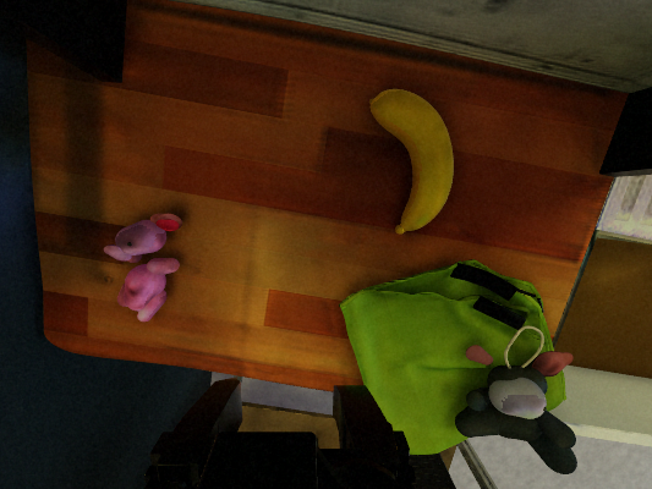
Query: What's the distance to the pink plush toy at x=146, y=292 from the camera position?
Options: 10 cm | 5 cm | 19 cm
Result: 19 cm
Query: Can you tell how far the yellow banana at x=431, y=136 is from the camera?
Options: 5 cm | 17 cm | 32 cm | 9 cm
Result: 17 cm
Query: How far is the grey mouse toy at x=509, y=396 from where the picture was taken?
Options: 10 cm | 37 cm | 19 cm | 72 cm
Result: 19 cm
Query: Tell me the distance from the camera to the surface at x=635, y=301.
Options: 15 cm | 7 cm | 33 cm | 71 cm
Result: 33 cm
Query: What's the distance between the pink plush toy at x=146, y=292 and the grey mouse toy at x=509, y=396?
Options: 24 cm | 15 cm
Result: 24 cm
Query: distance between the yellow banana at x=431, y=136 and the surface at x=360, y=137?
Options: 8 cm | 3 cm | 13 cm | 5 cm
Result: 5 cm
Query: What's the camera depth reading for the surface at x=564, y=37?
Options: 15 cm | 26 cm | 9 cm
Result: 15 cm
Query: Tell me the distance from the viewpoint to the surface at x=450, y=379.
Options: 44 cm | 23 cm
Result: 23 cm
